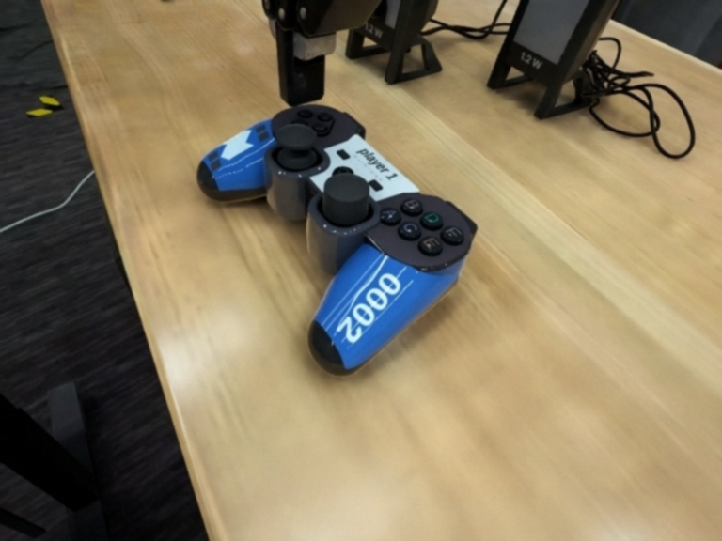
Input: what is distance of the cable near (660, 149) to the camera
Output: 0.328m
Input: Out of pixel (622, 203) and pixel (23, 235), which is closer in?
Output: pixel (622, 203)
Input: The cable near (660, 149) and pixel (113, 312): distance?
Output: 1.399m
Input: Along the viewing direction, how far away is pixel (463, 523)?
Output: 0.150m
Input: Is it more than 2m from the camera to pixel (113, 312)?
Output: no
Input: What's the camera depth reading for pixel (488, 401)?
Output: 0.181m
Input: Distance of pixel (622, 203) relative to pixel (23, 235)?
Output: 1.772m
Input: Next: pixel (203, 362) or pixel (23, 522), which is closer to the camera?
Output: pixel (203, 362)
